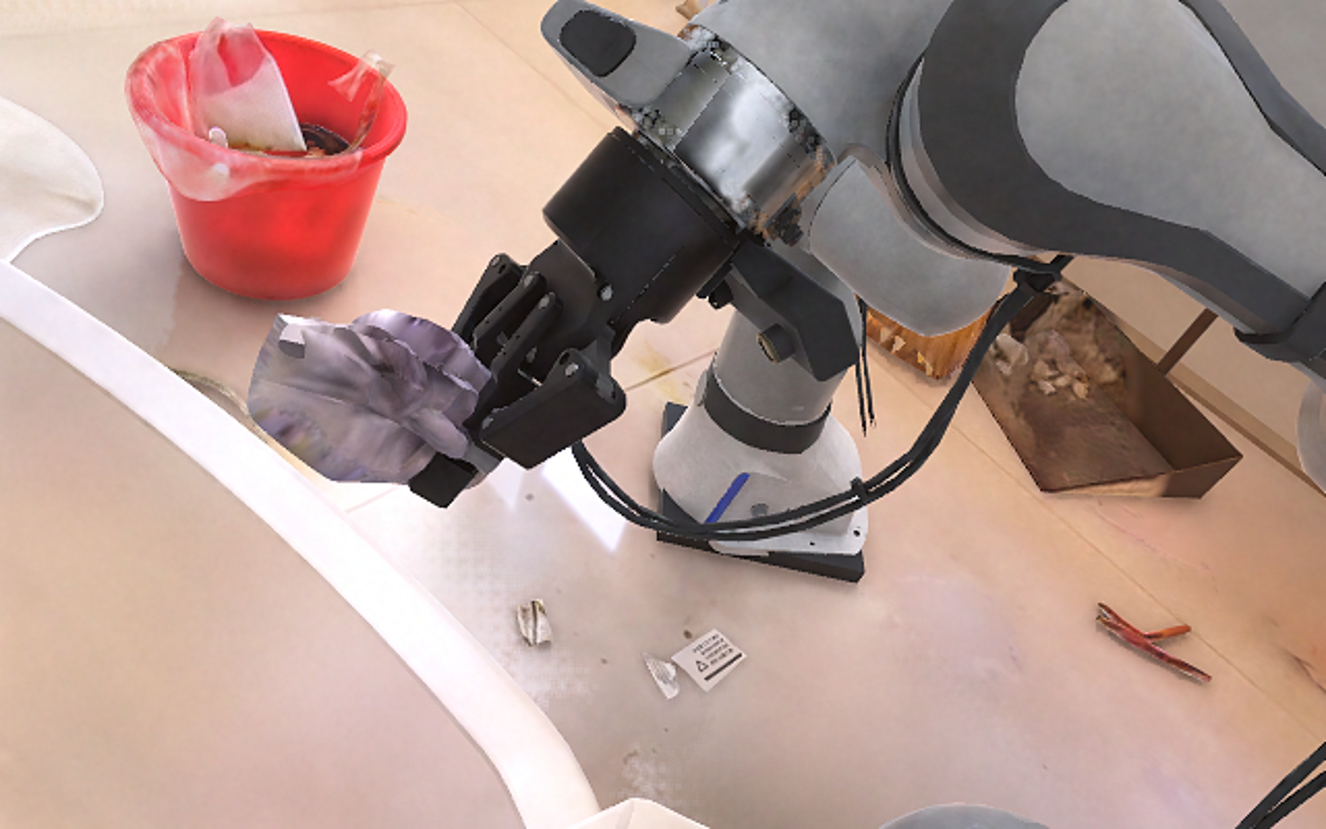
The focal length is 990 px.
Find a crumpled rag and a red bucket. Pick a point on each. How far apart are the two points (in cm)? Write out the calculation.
Crumpled rag: at (353, 415), depth ≈ 40.8 cm
Red bucket: at (276, 247), depth ≈ 92.9 cm
Gap in the image plane ≈ 28.4 cm
Depth gap = 92.9 − 40.8 = 52.1 cm
Total distance = √(gap in the image plane² + depth gap²) = √(28.4² + 52.1²) = 59.3 cm
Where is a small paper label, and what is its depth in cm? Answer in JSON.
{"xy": [705, 653], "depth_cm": 84.0}
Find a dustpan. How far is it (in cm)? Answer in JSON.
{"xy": [1099, 419], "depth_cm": 126.7}
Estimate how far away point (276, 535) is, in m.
0.189
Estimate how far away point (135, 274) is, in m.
0.960
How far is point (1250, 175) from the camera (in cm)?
30.7
